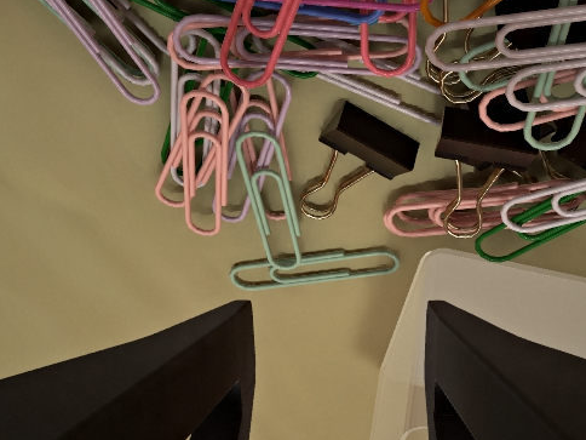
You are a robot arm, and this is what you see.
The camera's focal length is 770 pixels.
Input: How much extra distance from the camera does the point at column 335, row 236 have compared with the point at column 465, row 133? Report lengths in inches.
Output: About 2 in
Input: What's the camera depth reading for the point at column 271, row 361? Report lengths in inches.
Output: About 10 in
Input: Which is closer: the binder clip located at column 377, row 142, the point at column 570, row 270?
Output: The binder clip located at column 377, row 142
Input: How far does the camera sit from the point at column 188, row 164? Report lengths in inches.
Output: About 7 in
Input: How far does the camera sit from the point at column 283, row 24? Report lengths in inches.
Output: About 6 in
Input: How distant is the binder clip located at column 377, row 142 from the point at column 570, row 270? Report lengths in inches.
Output: About 3 in
Input: How distant is the point at column 271, row 361 from the point at column 188, row 164? Report lengths in inches.
Output: About 4 in
